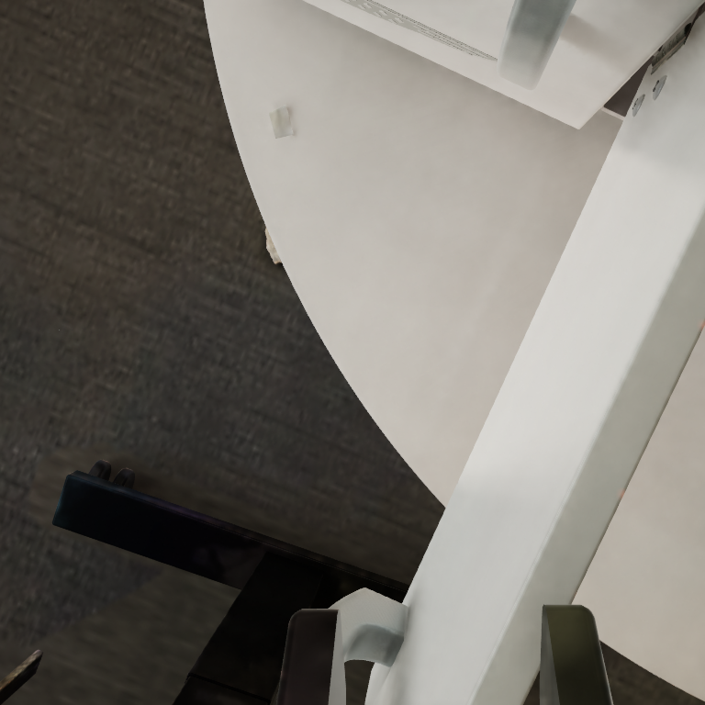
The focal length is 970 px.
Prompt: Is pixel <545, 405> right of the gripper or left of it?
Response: I'd say right.

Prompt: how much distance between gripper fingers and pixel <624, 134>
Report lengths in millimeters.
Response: The fingertips are 221 millimeters from pixel <624, 134>.

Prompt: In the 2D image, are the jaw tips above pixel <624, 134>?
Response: No.

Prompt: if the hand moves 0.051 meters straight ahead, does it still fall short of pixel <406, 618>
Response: Yes.

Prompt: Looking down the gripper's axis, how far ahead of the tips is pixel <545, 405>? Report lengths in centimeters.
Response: Still 9.6 centimeters.

